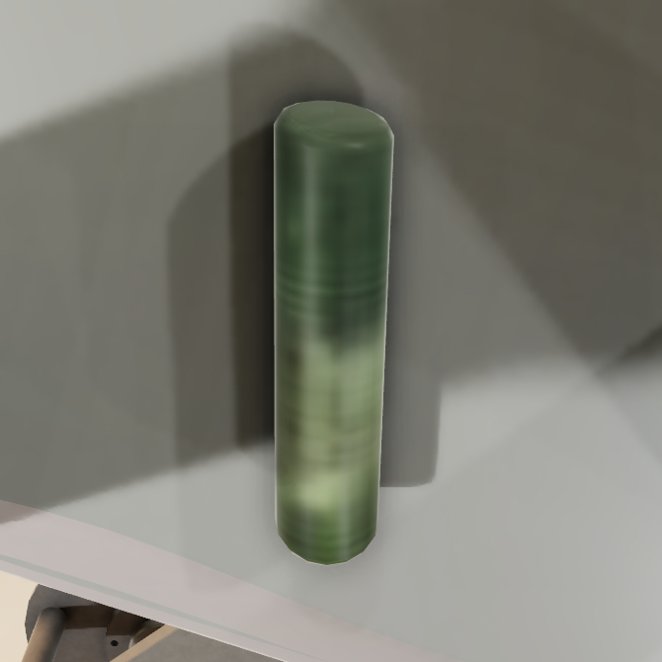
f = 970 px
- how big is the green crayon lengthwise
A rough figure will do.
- 3 cm.
